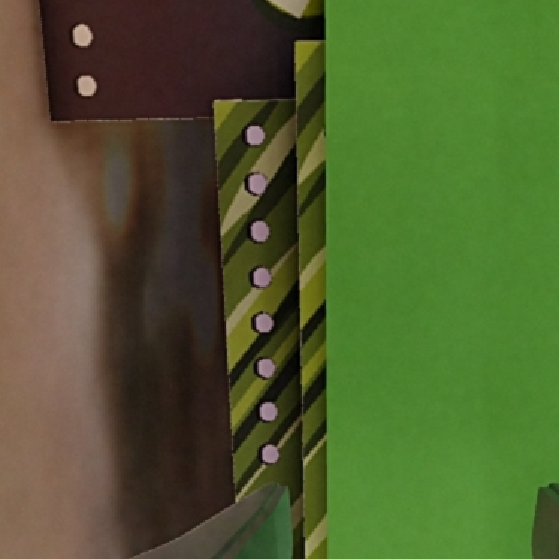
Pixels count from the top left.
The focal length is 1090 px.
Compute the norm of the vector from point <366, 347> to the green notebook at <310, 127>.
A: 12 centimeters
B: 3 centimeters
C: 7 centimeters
B
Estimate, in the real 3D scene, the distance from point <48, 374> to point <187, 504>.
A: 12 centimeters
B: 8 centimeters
A
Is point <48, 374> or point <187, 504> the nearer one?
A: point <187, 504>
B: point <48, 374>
B
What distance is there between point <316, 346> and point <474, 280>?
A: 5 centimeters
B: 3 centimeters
B
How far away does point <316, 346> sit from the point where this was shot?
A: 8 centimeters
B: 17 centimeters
B
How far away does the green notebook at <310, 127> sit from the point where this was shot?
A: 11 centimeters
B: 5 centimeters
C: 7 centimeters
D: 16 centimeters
D
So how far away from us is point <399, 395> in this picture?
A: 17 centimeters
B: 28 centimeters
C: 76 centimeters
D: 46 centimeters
A
